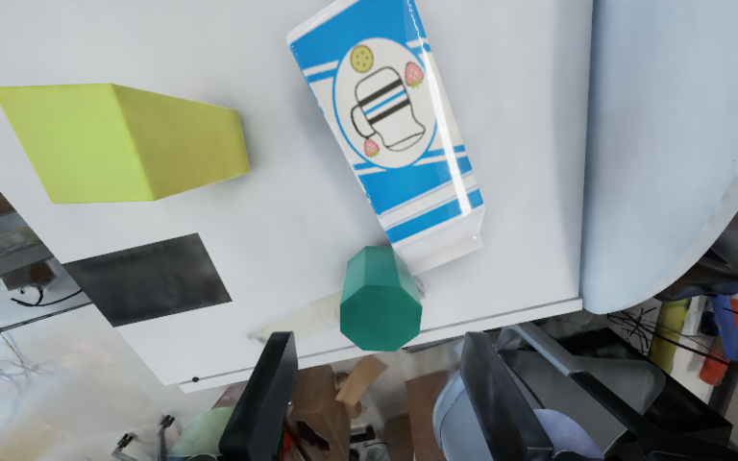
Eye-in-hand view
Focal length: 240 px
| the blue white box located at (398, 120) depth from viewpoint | 8cm. |
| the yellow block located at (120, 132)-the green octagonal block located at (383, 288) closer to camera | The yellow block. |
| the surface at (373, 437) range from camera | 141cm. |
